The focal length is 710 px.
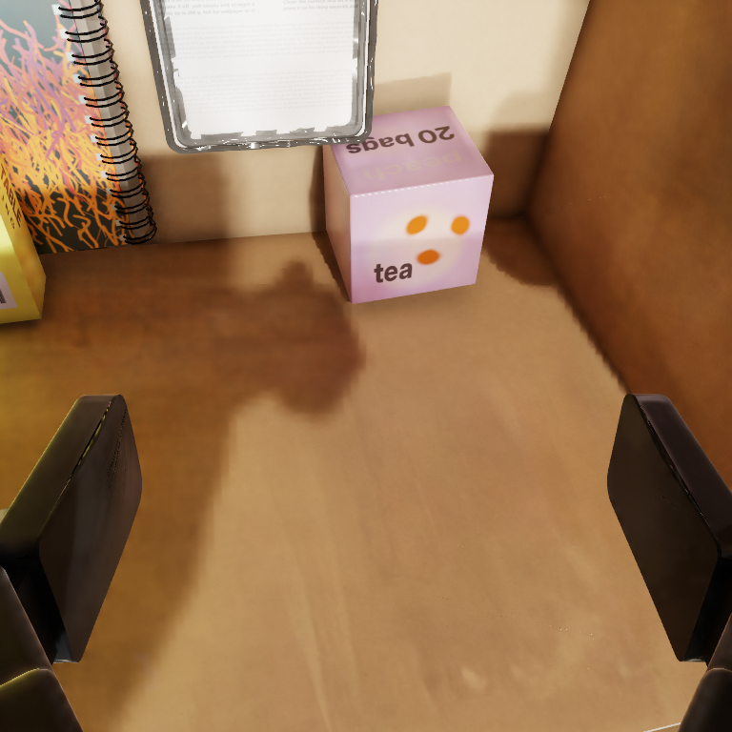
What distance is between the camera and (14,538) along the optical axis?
0.087 m

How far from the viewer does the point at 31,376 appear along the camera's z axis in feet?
0.966

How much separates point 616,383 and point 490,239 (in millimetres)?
110

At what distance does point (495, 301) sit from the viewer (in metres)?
0.352

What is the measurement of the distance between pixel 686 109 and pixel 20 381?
0.283 m

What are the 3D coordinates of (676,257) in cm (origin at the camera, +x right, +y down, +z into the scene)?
(12.2, -4.3, 27.8)

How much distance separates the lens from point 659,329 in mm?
293

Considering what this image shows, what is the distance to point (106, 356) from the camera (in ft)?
1.000

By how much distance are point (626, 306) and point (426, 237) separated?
9.4 centimetres

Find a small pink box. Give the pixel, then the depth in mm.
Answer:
(390,221), 300 mm

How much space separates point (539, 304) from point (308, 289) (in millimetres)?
116

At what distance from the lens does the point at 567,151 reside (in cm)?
34.6

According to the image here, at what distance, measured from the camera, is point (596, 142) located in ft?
1.056

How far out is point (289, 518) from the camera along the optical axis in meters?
0.261

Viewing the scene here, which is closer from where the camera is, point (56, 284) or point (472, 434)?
point (472, 434)

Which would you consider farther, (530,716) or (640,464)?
(530,716)

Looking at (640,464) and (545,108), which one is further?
(545,108)

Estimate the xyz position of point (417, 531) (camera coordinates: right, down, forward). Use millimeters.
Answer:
(19, 61, 261)
